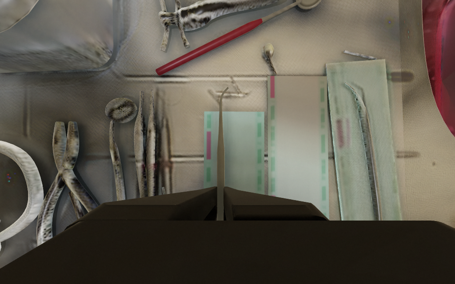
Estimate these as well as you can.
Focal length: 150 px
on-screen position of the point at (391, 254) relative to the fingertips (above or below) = Below
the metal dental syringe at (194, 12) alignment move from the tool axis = Left by 0.8 in and up by 5.2 in
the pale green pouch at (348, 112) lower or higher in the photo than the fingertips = Higher
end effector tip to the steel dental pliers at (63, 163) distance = 4.9 in
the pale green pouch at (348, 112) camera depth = 4.9 in
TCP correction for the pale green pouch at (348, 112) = Right by 4.1 in and up by 2.3 in
